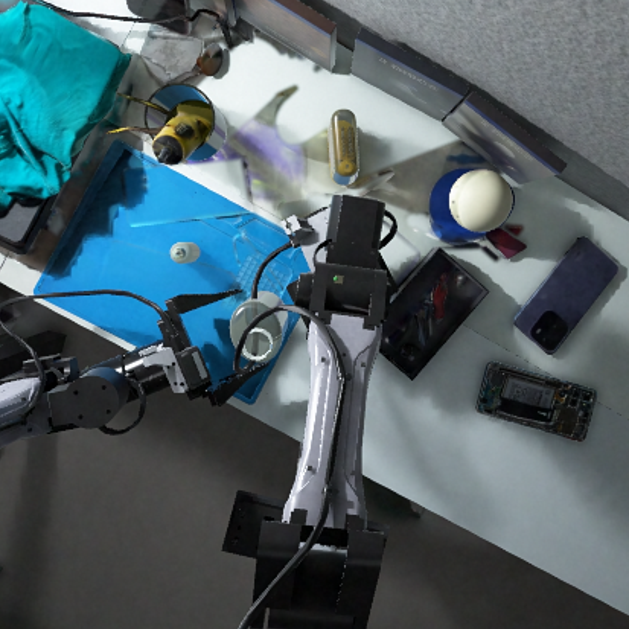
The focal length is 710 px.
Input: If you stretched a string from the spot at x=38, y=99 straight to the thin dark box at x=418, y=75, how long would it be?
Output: 16.9 in
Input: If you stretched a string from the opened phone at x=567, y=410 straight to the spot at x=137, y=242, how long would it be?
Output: 24.3 in
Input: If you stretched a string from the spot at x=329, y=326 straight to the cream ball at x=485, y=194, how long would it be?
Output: 13.3 in
